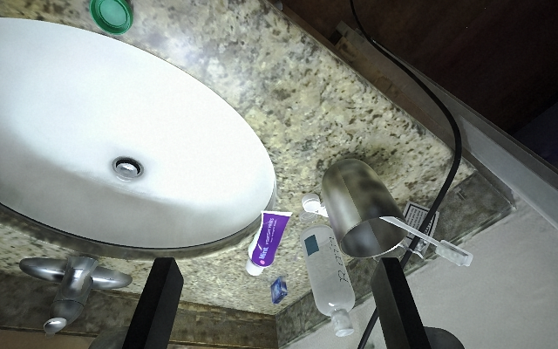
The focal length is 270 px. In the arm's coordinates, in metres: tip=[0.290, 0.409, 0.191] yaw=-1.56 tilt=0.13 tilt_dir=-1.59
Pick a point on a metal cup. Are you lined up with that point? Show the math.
Metal cup: at (354, 195)
Spot straight below the gripper: (253, 75)
Offset right in the picture ≈ 0.104 m
Offset up in the picture ≈ -0.115 m
Picture right, in the arm's axes = (cos(yaw), sin(yaw)) = (cos(-1.56), sin(-1.56)) = (0.011, -1.000)
Picture up, in the arm's axes = (-sin(yaw), cos(yaw)) = (1.000, 0.011)
Move = offset right × picture right + offset up × picture up = 0.104 × (0.011, -1.000) + (-0.115) × (1.000, 0.011) = (-0.114, -0.105) m
Target = tip + move = (0.290, 0.409) + (-0.114, -0.105) = (0.176, 0.304) m
Length of the move = √((-0.114)² + (-0.105)²) = 0.155 m
Lined up (within 0.02 m)? 0.155 ≥ 0.02, so no
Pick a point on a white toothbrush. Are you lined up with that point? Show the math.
White toothbrush: at (459, 256)
Spot straight below the gripper: (253, 75)
Offset right in the picture ≈ 0.160 m
Offset up in the picture ≈ -0.098 m
Picture right, in the arm's axes = (cos(yaw), sin(yaw)) = (cos(-1.56), sin(-1.56)) = (0.011, -1.000)
Picture up, in the arm's axes = (-sin(yaw), cos(yaw)) = (1.000, 0.011)
Move = offset right × picture right + offset up × picture up = 0.160 × (0.011, -1.000) + (-0.098) × (1.000, 0.011) = (-0.096, -0.161) m
Target = tip + move = (0.290, 0.409) + (-0.096, -0.161) = (0.194, 0.248) m
Length of the move = √((-0.096)² + (-0.161)²) = 0.187 m
Lined up (within 0.02 m)? 0.187 ≥ 0.02, so no
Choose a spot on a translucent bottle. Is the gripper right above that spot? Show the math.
Translucent bottle: at (326, 265)
Spot straight below the gripper: (253, 75)
Offset right in the picture ≈ 0.088 m
Offset up in the picture ≈ -0.259 m
Picture right, in the arm's axes = (cos(yaw), sin(yaw)) = (cos(-1.56), sin(-1.56)) = (0.011, -1.000)
Picture up, in the arm's axes = (-sin(yaw), cos(yaw)) = (1.000, 0.011)
Move = offset right × picture right + offset up × picture up = 0.088 × (0.011, -1.000) + (-0.259) × (1.000, 0.011) = (-0.258, -0.091) m
Target = tip + move = (0.290, 0.409) + (-0.258, -0.091) = (0.032, 0.318) m
Length of the move = √((-0.258)² + (-0.091)²) = 0.274 m
Lined up (within 0.02 m)? 0.274 ≥ 0.02, so no
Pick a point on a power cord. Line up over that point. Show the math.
Power cord: at (417, 214)
Spot straight below the gripper: (253, 75)
Offset right in the picture ≈ 0.244 m
Offset up in the picture ≈ -0.224 m
Picture right, in the arm's axes = (cos(yaw), sin(yaw)) = (cos(-1.56), sin(-1.56)) = (0.011, -1.000)
Picture up, in the arm's axes = (-sin(yaw), cos(yaw)) = (1.000, 0.011)
Move = offset right × picture right + offset up × picture up = 0.244 × (0.011, -1.000) + (-0.224) × (1.000, 0.011) = (-0.221, -0.246) m
Target = tip + move = (0.290, 0.409) + (-0.221, -0.246) = (0.069, 0.163) m
Length of the move = √((-0.221)² + (-0.246)²) = 0.331 m
Lined up before the move (within 0.02 m)? 0.331 ≥ 0.02, so no
